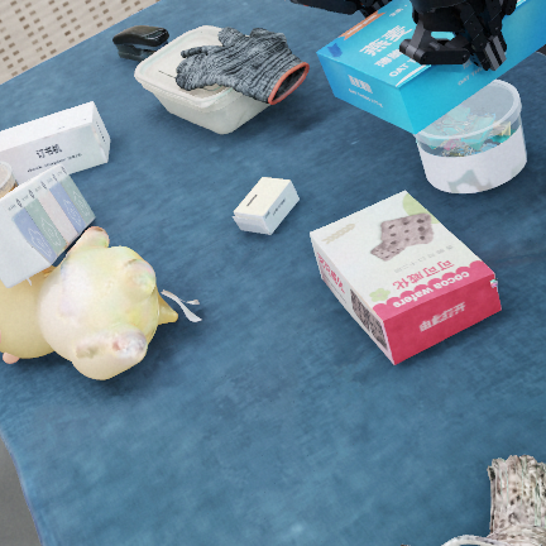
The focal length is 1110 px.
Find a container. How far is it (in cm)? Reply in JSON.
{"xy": [225, 110], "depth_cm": 126.9}
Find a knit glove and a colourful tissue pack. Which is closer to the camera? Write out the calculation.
Knit glove: at (274, 73), depth ≈ 122.6 cm
Colourful tissue pack: at (17, 244), depth ≈ 100.3 cm
Comparison: 100.3 < 122.6
Answer: colourful tissue pack
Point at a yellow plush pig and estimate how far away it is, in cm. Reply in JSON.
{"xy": [106, 287], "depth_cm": 99.1}
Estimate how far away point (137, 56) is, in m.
1.54
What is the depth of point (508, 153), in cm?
102.2
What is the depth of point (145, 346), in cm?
98.8
